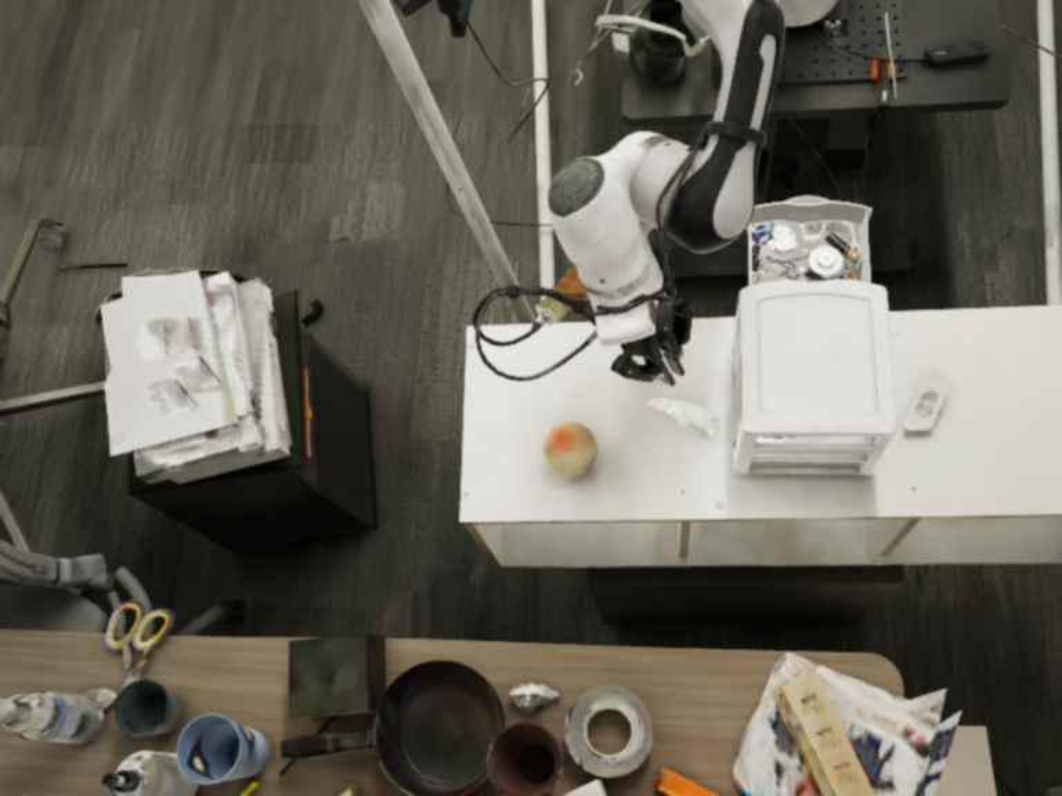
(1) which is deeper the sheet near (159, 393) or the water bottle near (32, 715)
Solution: the sheet
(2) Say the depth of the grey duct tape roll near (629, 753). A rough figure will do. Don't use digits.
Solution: one hundred thirty-six centimetres
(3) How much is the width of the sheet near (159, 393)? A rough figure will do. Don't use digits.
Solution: twenty-one centimetres
